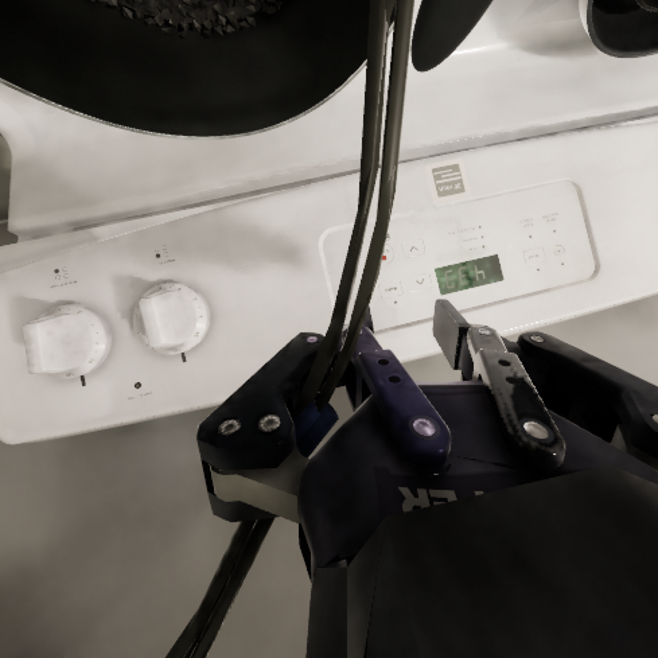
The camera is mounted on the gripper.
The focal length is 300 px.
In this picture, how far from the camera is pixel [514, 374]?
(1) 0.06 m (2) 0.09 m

2

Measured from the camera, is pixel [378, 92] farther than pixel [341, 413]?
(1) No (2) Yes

1

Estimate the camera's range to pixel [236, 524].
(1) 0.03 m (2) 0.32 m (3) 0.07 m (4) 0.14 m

2

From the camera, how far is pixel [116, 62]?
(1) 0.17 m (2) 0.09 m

1

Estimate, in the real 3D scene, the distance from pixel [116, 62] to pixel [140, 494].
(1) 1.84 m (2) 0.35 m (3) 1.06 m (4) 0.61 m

2

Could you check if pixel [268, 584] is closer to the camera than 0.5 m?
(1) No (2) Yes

2

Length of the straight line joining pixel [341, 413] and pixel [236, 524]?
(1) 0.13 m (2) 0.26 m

1

